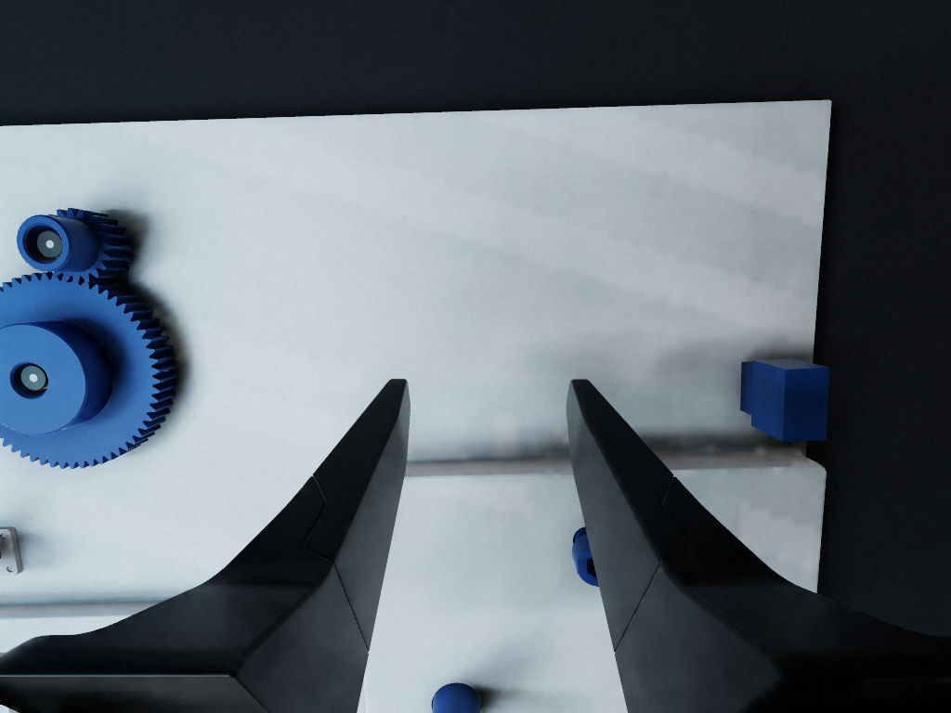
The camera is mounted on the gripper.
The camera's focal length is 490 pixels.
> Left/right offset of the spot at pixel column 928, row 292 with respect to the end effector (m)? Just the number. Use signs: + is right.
0.149
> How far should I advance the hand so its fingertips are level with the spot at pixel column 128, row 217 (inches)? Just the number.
2.4
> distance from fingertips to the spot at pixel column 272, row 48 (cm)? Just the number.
12.9
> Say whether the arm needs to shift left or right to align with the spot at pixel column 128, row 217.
left
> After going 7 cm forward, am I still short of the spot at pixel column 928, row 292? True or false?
false
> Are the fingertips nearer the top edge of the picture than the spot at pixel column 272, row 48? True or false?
false
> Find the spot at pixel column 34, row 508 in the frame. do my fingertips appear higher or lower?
higher
